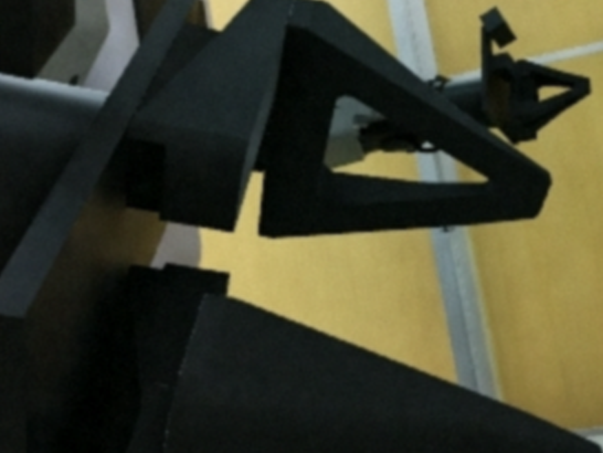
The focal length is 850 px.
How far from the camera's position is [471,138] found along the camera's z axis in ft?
0.69

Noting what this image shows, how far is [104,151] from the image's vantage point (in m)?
0.16

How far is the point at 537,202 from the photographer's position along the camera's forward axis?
0.22 metres

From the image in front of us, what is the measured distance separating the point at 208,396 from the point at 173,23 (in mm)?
99

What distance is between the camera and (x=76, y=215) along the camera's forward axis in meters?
0.14

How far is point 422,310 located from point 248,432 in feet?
4.97

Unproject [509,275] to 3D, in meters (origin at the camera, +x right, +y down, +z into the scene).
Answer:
(0.376, 0.090, 1.533)

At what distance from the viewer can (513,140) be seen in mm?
901

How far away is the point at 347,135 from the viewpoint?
2.978 ft

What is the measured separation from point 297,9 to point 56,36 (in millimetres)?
64

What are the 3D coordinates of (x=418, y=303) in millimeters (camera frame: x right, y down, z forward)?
(221, 143, 1616)

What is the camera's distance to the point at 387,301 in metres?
1.63

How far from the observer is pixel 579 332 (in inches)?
58.61

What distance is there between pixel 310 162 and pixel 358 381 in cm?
9.9

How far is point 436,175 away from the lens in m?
1.58

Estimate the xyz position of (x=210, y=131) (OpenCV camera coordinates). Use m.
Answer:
(-0.017, -0.018, 0.165)
